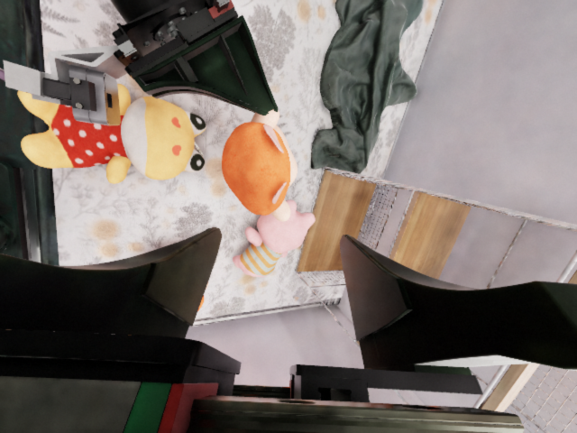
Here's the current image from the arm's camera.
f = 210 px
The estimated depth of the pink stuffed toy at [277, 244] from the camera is forty-four centimetres.
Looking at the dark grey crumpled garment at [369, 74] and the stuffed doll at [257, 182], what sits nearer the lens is the stuffed doll.
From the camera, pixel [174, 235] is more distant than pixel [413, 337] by thirty-five centimetres.
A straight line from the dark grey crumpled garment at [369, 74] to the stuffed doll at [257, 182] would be forty-four centimetres long.
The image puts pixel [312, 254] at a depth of fifty-eight centimetres.
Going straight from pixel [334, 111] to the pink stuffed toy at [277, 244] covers thirty-two centimetres.
